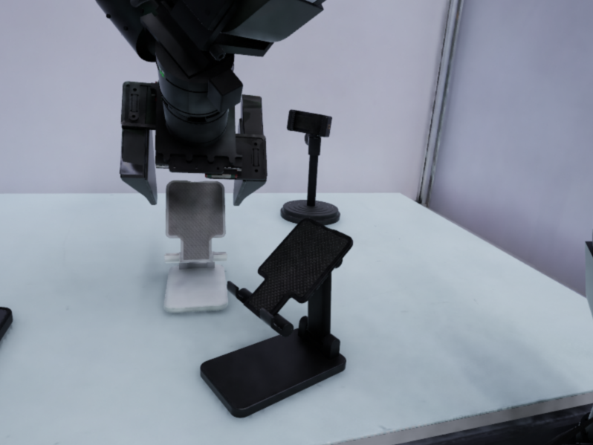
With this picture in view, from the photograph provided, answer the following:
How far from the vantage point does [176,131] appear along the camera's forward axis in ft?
1.33

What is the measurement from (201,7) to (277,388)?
284 millimetres

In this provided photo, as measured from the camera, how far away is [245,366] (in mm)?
381

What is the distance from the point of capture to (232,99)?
1.116 feet

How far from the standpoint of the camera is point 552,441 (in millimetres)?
234

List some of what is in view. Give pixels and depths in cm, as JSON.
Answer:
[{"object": "black phone stand", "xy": [300, 368], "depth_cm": 38.0}, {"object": "white phone stand", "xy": [194, 286], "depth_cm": 52.1}]

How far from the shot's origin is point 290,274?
14.33 inches

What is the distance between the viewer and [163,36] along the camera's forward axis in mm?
333

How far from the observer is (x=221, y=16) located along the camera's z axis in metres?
0.29

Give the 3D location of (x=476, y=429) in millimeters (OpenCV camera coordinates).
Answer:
(151, 174, 355)

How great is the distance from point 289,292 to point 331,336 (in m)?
0.07

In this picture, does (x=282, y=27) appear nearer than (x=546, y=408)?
Yes

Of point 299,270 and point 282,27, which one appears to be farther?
point 299,270

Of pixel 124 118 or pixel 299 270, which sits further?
pixel 124 118

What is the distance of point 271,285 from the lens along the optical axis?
36.7 centimetres

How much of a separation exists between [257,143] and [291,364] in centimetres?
22.3

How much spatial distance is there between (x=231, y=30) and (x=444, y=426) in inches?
13.20

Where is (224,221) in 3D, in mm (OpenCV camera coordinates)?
(-83, -2, 516)
